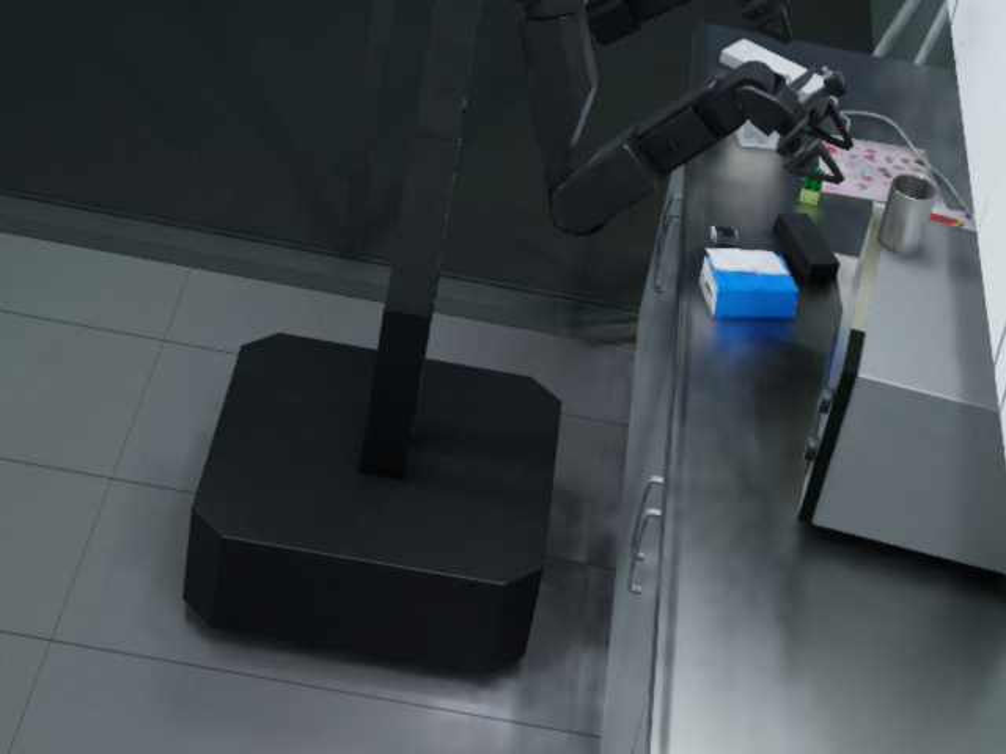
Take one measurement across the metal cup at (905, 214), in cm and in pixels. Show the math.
Real span ≈ 11.7 cm
Endpoints: (893, 252), (918, 176)
Span in pixels = √((918 - 893)² + (252 - 176)²) = 80 px
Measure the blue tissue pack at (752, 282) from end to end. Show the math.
Real span ≈ 15.3 cm
Endpoints: (699, 282), (794, 282)
Span in pixels = 794 - 699 = 95 px
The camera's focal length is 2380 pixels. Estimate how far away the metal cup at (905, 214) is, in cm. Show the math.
Distance from the camera = focal length · real span / span in pixels = 2380 · 11.7 / 80 = 348.1 cm
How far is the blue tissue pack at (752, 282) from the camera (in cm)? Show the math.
Distance from the camera = focal length · real span / span in pixels = 2380 · 15.3 / 95 = 383.3 cm
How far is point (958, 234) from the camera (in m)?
3.536
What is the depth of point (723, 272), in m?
3.792
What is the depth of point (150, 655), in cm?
408.2
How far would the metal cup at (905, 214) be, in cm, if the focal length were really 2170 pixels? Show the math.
Distance from the camera = focal length · real span / span in pixels = 2170 · 11.7 / 80 = 317.4 cm
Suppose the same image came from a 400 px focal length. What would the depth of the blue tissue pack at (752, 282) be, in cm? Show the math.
Distance from the camera = focal length · real span / span in pixels = 400 · 15.3 / 95 = 64.4 cm
